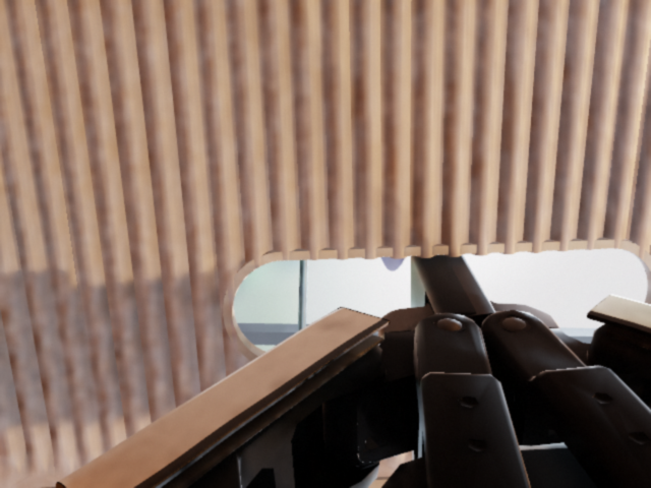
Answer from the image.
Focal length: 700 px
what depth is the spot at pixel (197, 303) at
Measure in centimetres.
The camera is 16.1 centimetres from the spot at pixel (197, 303).
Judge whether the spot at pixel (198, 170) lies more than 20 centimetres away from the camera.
No.
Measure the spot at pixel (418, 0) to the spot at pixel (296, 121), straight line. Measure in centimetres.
~3.5 centimetres
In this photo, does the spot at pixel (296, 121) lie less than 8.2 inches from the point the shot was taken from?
Yes.
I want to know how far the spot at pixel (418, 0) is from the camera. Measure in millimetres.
141 millimetres, roughly.
